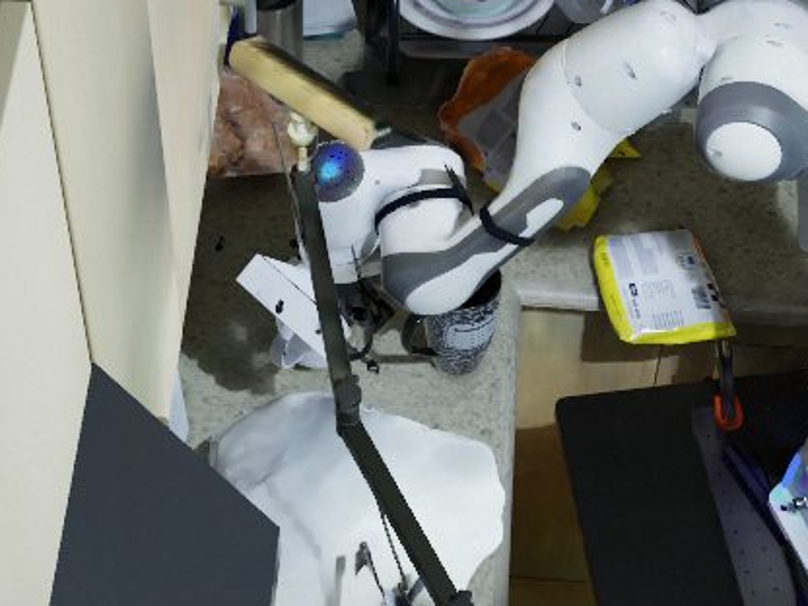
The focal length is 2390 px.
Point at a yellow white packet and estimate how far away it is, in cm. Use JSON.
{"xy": [632, 270], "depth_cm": 282.4}
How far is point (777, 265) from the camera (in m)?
2.87
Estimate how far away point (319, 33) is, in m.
3.06
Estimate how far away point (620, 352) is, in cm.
297.1
